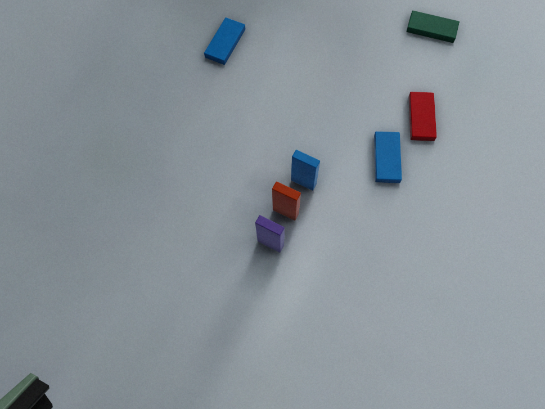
How far does the blue domino at (x=309, y=170) sit from the purple domino at (x=269, y=228)? Tell me briefly.
Answer: Looks like 5.9 cm.
Is point (x=473, y=299) in front of the green domino at (x=428, y=28), as seen from the camera?
Answer: yes
How far off is the green domino at (x=428, y=28) from the orange-red domino at (x=285, y=205)? Tell me briefly.
Answer: The distance is about 22.3 cm.
Using depth, how far is point (x=473, y=299) from the red domino at (x=420, y=106)? Tell me briefly.
Answer: Just about 16.6 cm.
Looking at this photo, what's the depth of the orange-red domino at (x=285, y=205)? Tell me briefly.
Answer: About 41.3 cm.
Report the depth value at the red domino at (x=420, y=106). Tell me briefly.
Answer: About 46.3 cm from the camera.
what depth is the blue domino at (x=309, y=170) at
Tell me briefly.
Answer: Estimated at 41.2 cm.
Give me the direct distance from point (x=377, y=309) to point (x=414, y=172). Tell me briefly.
Answer: Best guess: 11.8 cm.
